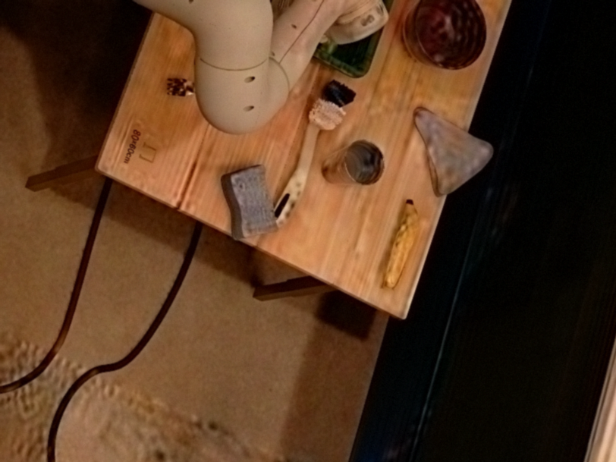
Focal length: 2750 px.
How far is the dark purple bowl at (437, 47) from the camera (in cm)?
467.2
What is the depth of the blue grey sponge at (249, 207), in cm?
436.8
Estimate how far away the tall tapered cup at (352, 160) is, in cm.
462.8
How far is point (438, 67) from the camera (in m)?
4.52
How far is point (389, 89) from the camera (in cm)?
455.1
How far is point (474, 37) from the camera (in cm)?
457.5
